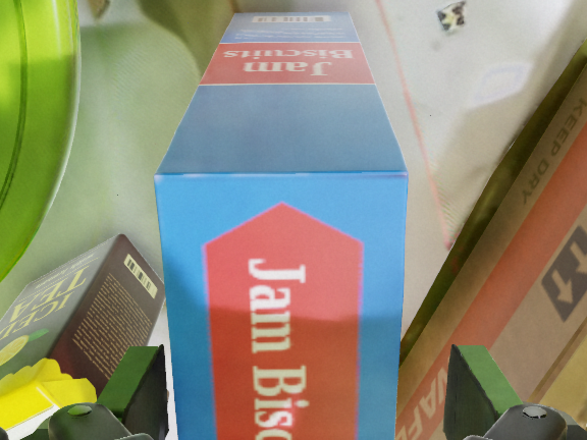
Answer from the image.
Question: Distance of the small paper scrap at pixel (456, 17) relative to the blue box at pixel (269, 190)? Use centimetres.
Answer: Roughly 21.1 cm

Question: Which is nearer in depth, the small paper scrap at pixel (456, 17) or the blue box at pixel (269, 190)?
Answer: The blue box

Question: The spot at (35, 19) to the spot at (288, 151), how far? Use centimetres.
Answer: Roughly 15.1 cm

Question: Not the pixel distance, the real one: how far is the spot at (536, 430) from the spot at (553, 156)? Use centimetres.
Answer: Roughly 23.6 cm

